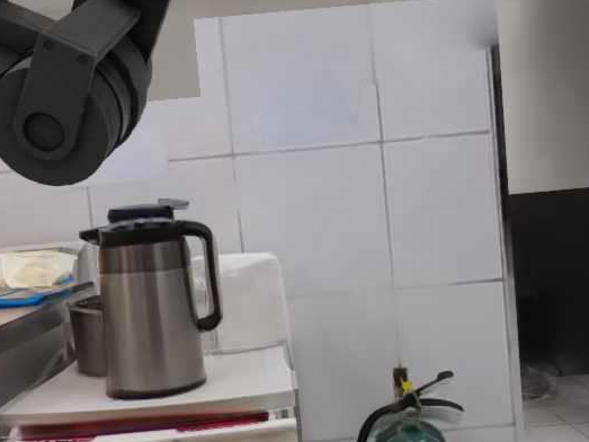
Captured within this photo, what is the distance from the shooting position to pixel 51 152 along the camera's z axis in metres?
0.349

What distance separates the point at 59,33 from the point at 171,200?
1.681ft

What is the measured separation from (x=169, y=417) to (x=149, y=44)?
47.6cm

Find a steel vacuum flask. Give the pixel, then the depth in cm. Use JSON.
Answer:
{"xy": [159, 361], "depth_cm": 77.0}

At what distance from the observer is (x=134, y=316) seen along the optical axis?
2.545 feet

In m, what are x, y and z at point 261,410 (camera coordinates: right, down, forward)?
(-0.044, 0.243, 0.748)

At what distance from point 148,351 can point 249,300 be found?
10.45 inches

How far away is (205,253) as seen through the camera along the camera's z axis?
2.760 ft

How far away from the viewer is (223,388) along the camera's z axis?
0.783 m

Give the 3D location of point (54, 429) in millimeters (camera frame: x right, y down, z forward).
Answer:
(-303, 261, 718)

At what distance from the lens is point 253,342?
100.8 centimetres

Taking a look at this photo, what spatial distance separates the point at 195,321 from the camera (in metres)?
0.827

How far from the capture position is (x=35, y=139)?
13.67 inches

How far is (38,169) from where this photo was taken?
35.8 centimetres
